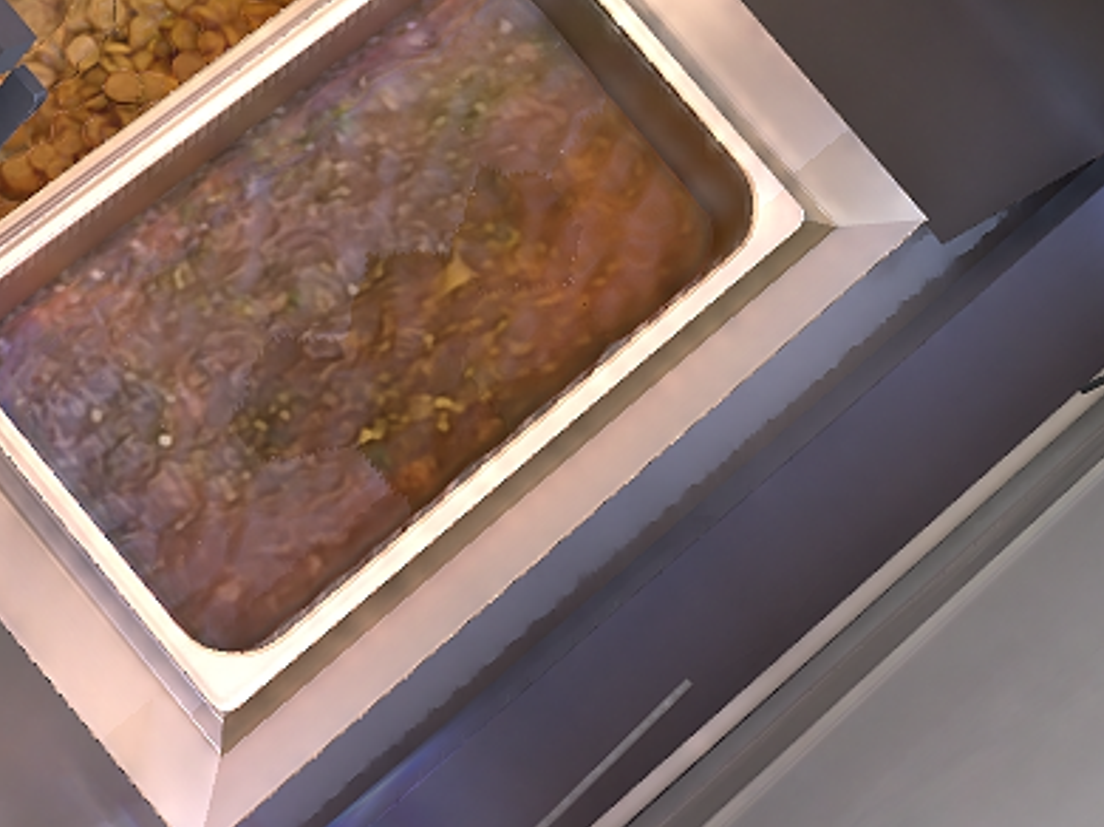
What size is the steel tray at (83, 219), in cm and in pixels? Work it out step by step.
Actual size ≈ 53.1 cm
Edge pixels: (62, 521), (654, 37)
Apparent size = √((654 - 62)² + (521 - 37)²) = 765 px
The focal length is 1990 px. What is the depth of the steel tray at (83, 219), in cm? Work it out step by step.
Distance from the camera = focal length × actual size / apparent size = 1990 × 53.1 / 765 = 138.1 cm
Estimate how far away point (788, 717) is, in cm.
166.7
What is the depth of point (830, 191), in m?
1.402
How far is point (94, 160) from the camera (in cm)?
133.2
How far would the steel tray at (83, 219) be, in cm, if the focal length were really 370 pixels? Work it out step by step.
Distance from the camera = focal length × actual size / apparent size = 370 × 53.1 / 765 = 25.7 cm
